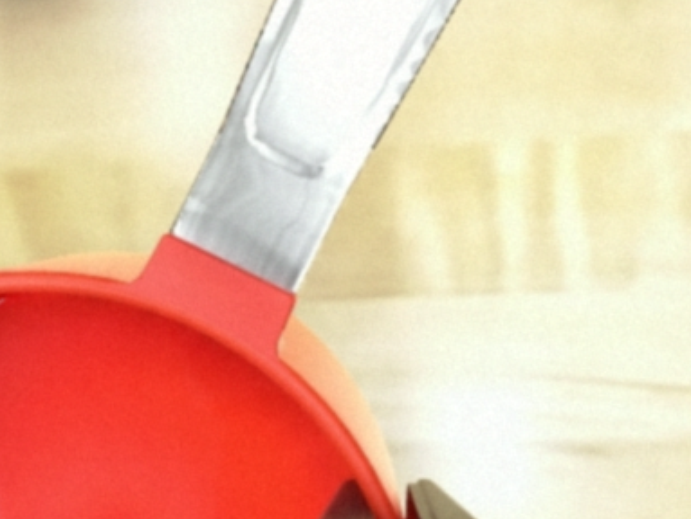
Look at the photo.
(1) What depth does the camera see point <515, 431> at, in cm? Tell me briefly.
Solution: The distance between the lens and point <515, 431> is 18.9 centimeters.
(2) Camera-wise, point <98, 505> or point <641, 316>, which is closer? Answer in a sentence.
Solution: Looking at point <98, 505> and point <641, 316>, what sits nearer the lens is point <98, 505>.
(3) What's the distance to point <491, 71> from the camera position, in cm? Tell me briefly.
Solution: Looking through the camera, point <491, 71> is about 17.1 centimeters away.
(4) How far off is point <307, 406> from point <670, 453>, in cm? Answer in a sentence.
Solution: In the real scene, point <670, 453> and point <307, 406> are separated by 10.5 centimeters, point to point.
(5) How far is point <444, 152> from me, looking through this camera, in cm? Tell me briefly.
Solution: The depth of point <444, 152> is 17.6 centimeters.
(6) Straight-line distance, point <98, 505> to point <491, 71>, in cm? Tell me briefly.
Solution: The straight-line distance between point <98, 505> and point <491, 71> is 8.8 centimeters.
(7) distance camera point <307, 406>
Report lengths in cm. Answer in a sentence.
Solution: Relative to the camera, point <307, 406> sits at a depth of 10.2 centimeters.
(8) How far is point <670, 453> from where the picture was taken, in cm? Tell me briefly.
Solution: By my estimate, point <670, 453> is 18.7 centimeters from the camera.
